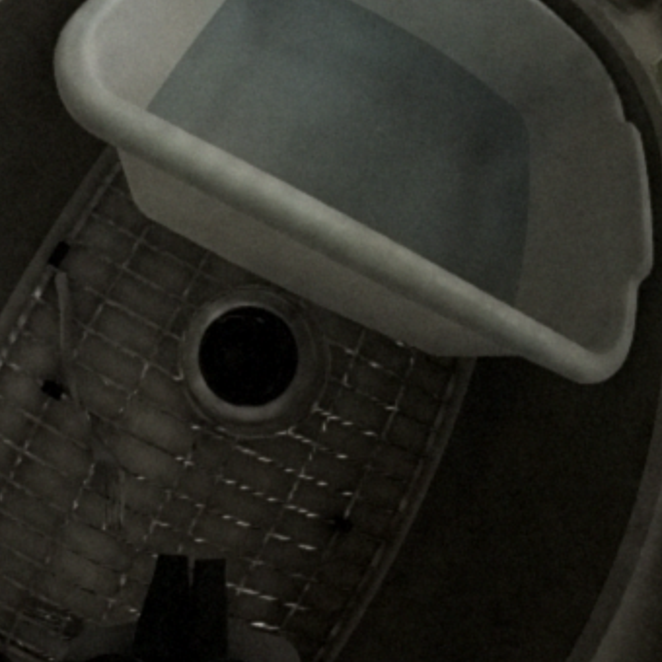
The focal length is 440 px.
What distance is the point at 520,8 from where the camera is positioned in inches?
11.28

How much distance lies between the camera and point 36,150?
206mm

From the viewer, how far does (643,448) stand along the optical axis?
0.220m

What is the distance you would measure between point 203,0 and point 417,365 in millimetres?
359

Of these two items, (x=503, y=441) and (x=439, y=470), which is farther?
(x=439, y=470)

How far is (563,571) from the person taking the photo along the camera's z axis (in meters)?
0.224

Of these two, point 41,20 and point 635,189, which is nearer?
point 41,20

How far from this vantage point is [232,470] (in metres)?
0.342

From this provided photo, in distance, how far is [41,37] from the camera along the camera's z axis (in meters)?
0.147

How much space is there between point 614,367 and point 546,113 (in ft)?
0.872

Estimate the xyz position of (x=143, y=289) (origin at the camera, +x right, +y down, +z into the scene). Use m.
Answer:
(-0.150, -0.032, 0.327)

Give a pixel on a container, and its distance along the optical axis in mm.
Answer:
(456, 191), 328 mm

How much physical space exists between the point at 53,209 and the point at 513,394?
1.311ft

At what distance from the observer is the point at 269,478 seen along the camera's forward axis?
35.3 centimetres

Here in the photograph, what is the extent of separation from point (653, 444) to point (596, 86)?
29.7 cm

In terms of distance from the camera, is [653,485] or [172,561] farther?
[653,485]

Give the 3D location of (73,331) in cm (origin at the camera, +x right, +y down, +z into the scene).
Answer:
(-20.0, 0.5, 29.9)

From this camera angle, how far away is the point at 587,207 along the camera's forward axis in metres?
0.300
